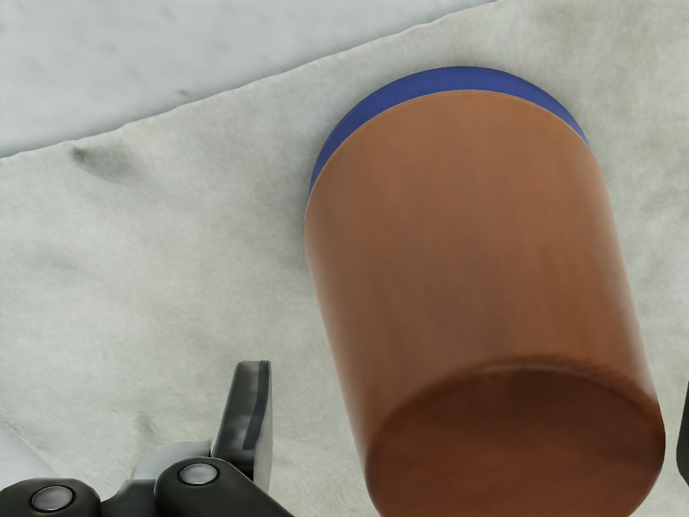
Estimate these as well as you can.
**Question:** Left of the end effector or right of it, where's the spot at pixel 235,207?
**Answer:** left

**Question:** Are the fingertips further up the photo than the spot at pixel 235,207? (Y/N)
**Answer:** N

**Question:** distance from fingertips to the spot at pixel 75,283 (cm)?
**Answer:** about 12.8 centimetres

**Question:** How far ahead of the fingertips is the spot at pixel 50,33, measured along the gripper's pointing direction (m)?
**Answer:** about 0.058 metres

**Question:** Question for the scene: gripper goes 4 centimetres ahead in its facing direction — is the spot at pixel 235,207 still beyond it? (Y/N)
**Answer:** Y

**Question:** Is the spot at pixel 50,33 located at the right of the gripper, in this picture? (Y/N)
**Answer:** N

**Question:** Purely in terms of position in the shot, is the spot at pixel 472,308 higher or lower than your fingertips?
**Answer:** higher

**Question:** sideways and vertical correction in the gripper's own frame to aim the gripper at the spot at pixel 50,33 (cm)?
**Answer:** left by 9.7 centimetres / up by 6.7 centimetres

